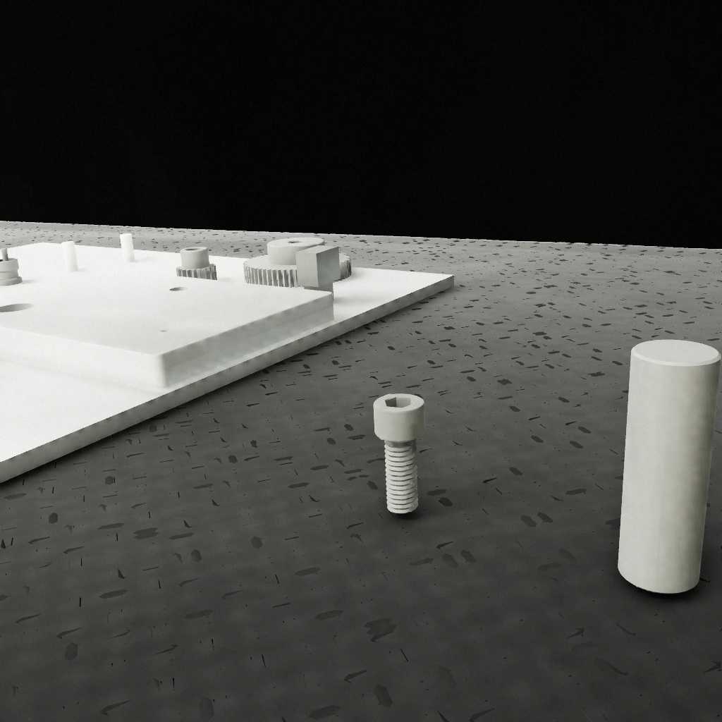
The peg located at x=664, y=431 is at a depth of 14.6 cm.
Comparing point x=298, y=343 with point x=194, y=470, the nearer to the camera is point x=194, y=470.
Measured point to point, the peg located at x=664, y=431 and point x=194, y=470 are 13.5 cm apart.
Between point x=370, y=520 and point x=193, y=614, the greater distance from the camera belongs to point x=370, y=520.
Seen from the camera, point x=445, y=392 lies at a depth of 28.1 cm.
